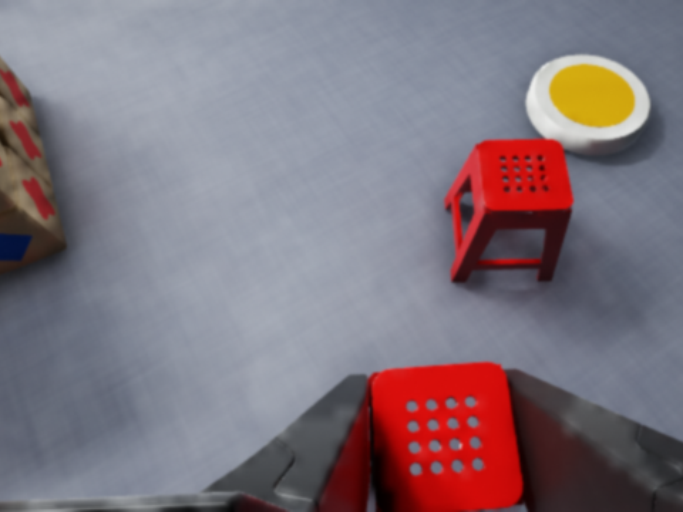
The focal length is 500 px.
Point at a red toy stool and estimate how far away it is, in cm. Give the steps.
Position in the image: (389, 477)
Endpoints: (370, 436), (515, 436)
Apparent size = 515 - 370 = 145 px
Real size ≈ 2.6 cm
Depth = focal length × real size / apparent size = 500 × 2.6 / 145 = 9.0 cm
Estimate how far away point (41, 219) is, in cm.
17.0
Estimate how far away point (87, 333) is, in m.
0.169
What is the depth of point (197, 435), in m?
0.154
